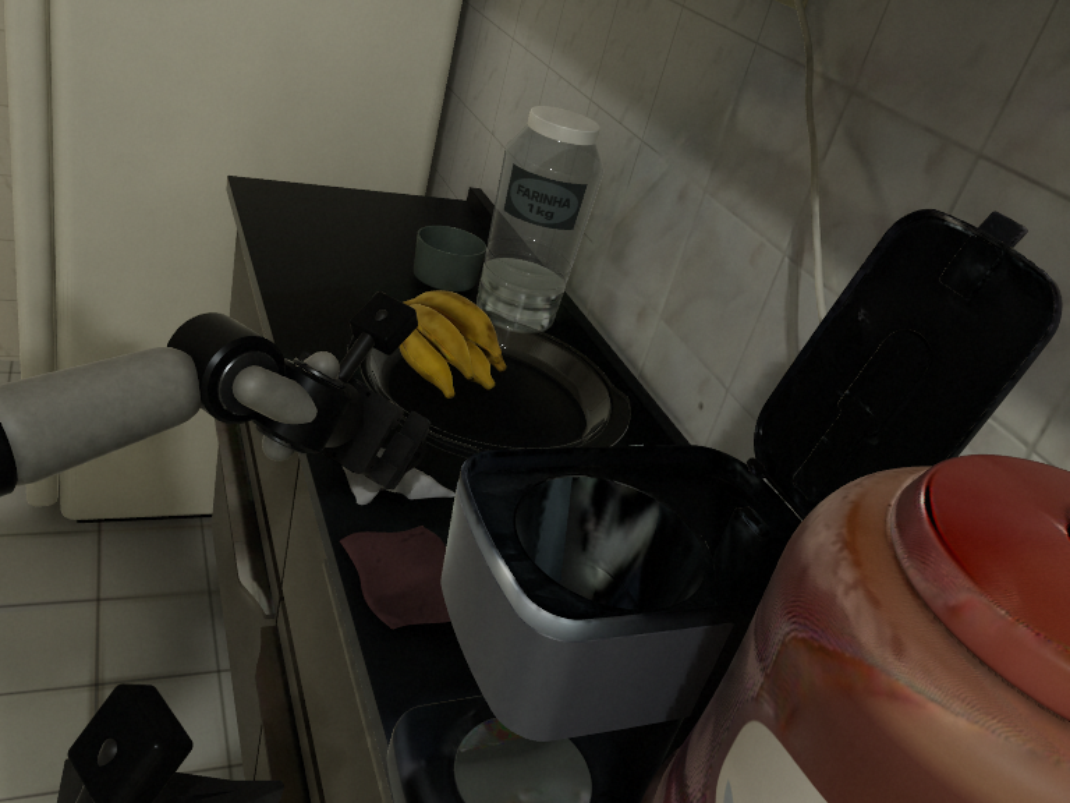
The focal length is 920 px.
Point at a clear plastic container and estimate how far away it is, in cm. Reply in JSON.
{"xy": [530, 272], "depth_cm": 119.6}
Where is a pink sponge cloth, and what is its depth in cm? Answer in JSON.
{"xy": [386, 577], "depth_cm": 79.1}
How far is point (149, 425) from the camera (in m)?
0.584
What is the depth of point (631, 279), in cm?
117.1
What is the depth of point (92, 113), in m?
1.481
